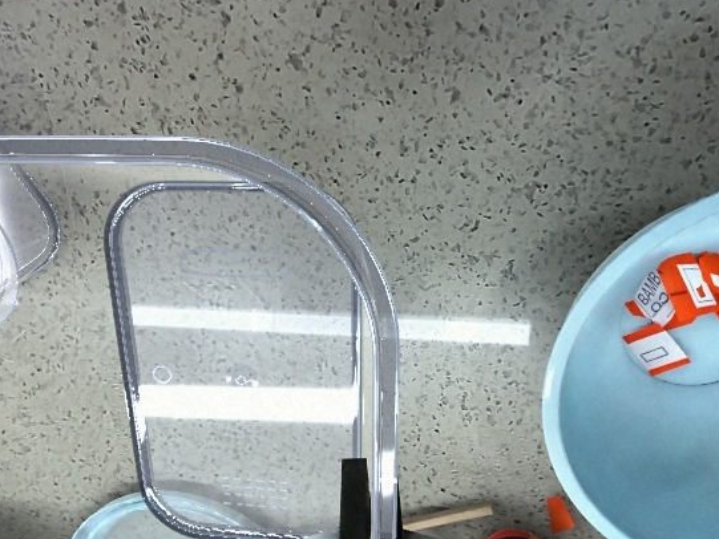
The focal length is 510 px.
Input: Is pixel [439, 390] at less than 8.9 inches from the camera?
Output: No
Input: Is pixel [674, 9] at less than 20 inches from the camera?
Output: Yes
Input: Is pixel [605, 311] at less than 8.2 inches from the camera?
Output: No
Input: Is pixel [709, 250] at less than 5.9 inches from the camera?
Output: No
